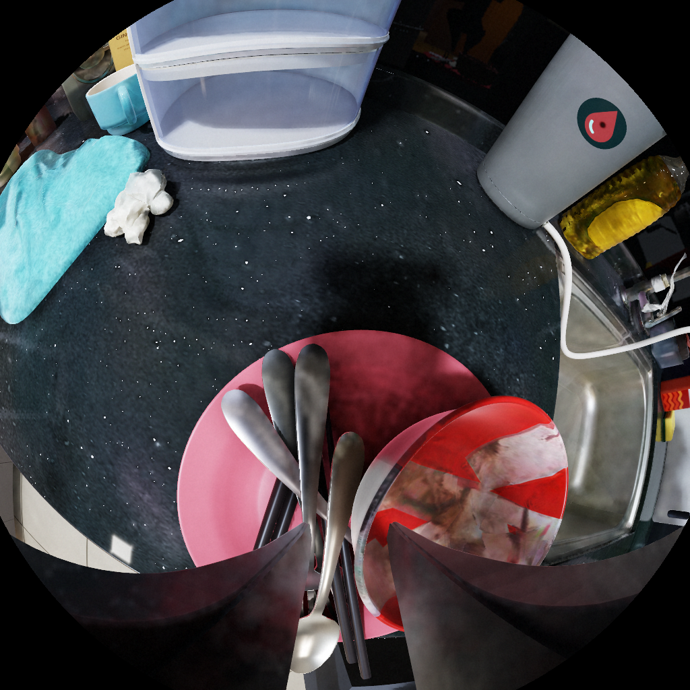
How far away from the viewer does the spot at <242, 238> sit? Answer: Somewhere near 6.8 inches.
Depth of the black chopstick at <348, 577> from the viewer? Answer: Around 4.6 inches.
Which would the camera see as farther away: the spot at <492, 492> or the grey water filter canister at <531, 182>? Answer: The grey water filter canister at <531, 182> is deeper.
Compute the depth of the bottle at <607, 218> in camera coordinates. Answer: It's roughly 7.9 inches from the lens.
If I'm looking through this camera, how far away is the metal utensil at <308, 384>? Answer: That's 4.9 inches.
The metal spoon at <312, 637> or the spot at <626, 362>, which one's closer? Answer: The closer one is the metal spoon at <312, 637>.
